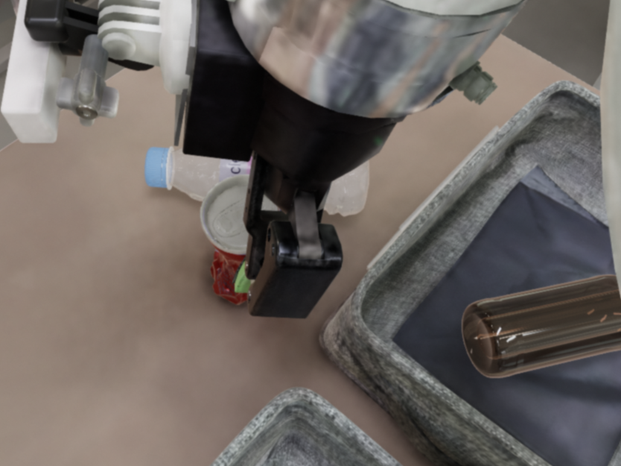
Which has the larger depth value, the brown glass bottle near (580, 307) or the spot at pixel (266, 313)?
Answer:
That's the brown glass bottle near (580, 307).
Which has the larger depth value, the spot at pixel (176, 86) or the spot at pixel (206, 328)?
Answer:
That's the spot at pixel (206, 328).
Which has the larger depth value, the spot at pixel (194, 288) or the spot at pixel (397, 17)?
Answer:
That's the spot at pixel (194, 288).
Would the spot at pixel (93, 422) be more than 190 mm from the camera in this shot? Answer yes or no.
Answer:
yes
